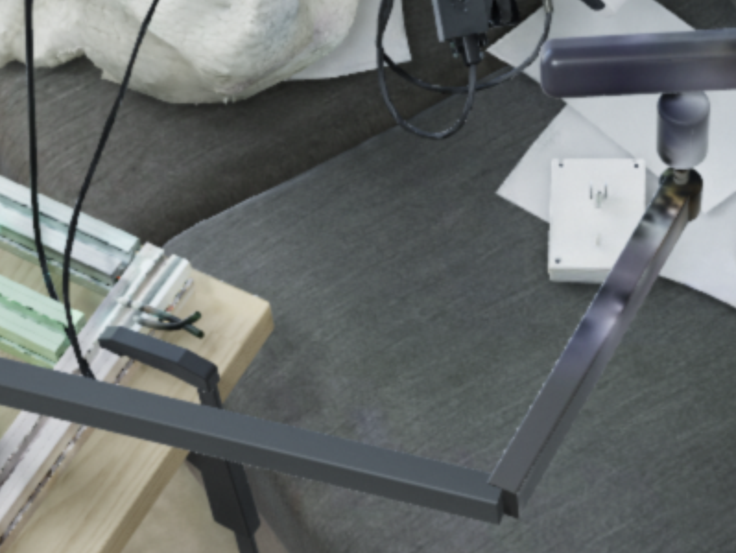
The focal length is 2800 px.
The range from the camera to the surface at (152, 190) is 2.4 metres.
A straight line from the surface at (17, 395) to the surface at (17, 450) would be 0.4 metres long.
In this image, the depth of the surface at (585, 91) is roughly 1.6 metres.
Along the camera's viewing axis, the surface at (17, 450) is 2.0 metres out.
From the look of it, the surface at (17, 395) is 1.6 metres from the camera.
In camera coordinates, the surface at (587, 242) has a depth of 2.4 metres.
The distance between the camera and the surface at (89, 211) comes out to 2.4 metres.
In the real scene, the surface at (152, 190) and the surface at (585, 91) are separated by 0.9 metres, point to point.
